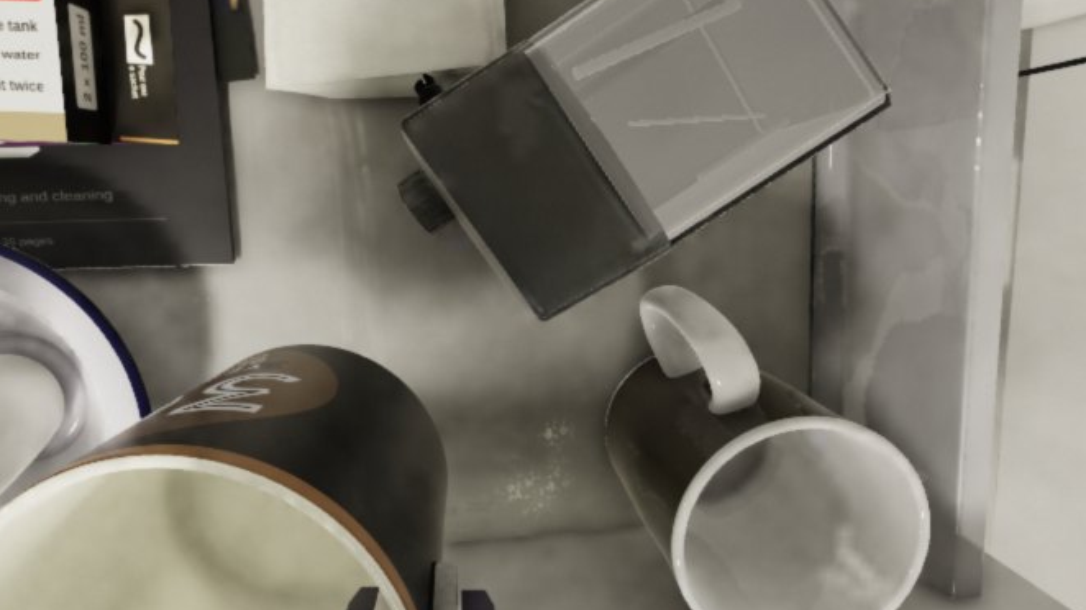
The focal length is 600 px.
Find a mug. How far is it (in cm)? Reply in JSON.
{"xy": [763, 461], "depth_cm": 29.7}
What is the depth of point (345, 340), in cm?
29.5
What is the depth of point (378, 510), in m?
0.12
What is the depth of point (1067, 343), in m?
0.83
